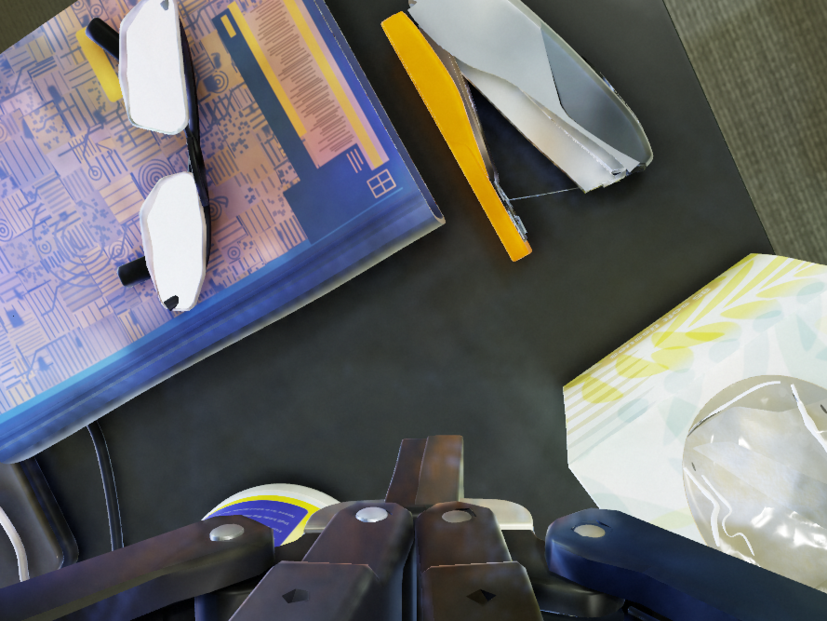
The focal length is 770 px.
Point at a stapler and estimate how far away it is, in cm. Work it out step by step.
Location: (535, 64)
Edges: (442, 136), (584, 57)
Size in the image = sqrt((584 - 442)^2 + (136 - 57)^2) = 162 px
Actual size: about 7.1 cm
Distance = focal length * actual size / size in the image = 770 * 7.1 / 162 = 33.7 cm
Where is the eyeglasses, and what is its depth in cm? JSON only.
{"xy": [155, 50], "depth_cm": 32.3}
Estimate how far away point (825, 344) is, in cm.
24.9
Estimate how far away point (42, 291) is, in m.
0.36
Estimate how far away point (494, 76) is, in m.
0.35
